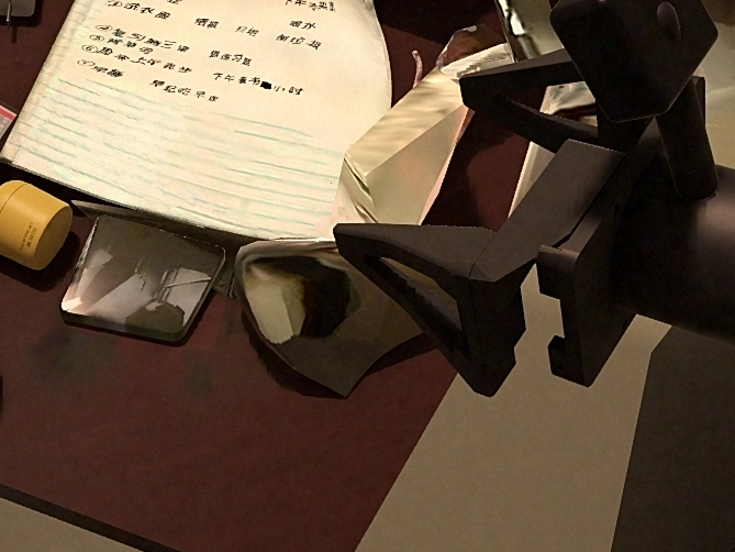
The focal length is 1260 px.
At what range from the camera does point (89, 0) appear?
74.9 cm

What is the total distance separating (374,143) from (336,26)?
0.499 ft

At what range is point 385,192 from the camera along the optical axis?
0.64 m

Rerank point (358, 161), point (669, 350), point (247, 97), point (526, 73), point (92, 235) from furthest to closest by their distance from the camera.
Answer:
point (669, 350) > point (247, 97) > point (92, 235) > point (358, 161) > point (526, 73)

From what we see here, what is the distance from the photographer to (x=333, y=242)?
660mm

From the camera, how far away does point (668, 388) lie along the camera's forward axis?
149.0 cm

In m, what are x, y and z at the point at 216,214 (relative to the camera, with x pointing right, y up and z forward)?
(-0.084, 0.034, 0.696)

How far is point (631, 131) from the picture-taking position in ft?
1.57

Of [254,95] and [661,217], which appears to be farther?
[254,95]

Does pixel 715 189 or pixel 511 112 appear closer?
pixel 715 189

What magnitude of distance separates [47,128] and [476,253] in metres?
0.36

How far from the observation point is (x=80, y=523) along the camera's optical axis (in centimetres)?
61.7

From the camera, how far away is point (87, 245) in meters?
0.67

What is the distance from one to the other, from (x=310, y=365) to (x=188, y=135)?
0.16 metres

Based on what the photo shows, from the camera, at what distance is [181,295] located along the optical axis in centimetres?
66.1

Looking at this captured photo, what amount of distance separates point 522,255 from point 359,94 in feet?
1.20

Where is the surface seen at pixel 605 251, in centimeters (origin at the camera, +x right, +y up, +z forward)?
(7.8, 0.8, 41.3)

